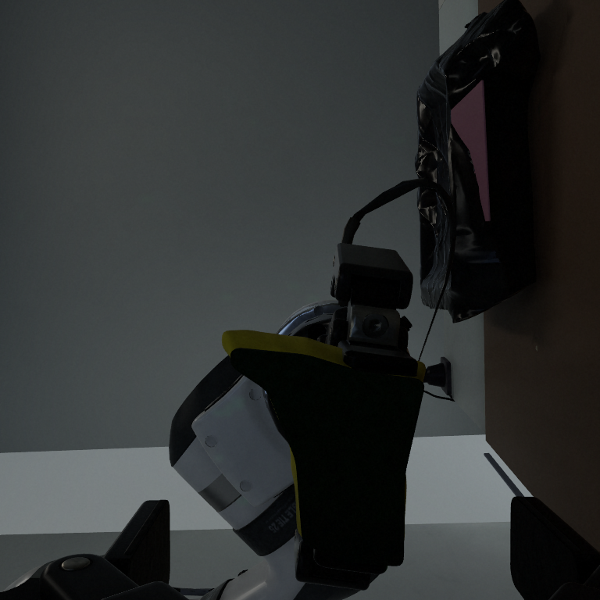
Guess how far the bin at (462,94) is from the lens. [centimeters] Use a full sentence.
Seen from the camera, the bin at (462,94) lies at a depth of 74.0 centimeters.

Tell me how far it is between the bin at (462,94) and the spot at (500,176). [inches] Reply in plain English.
Straight-line distance, the bin at (462,94) to the spot at (500,176): 4.2 inches.

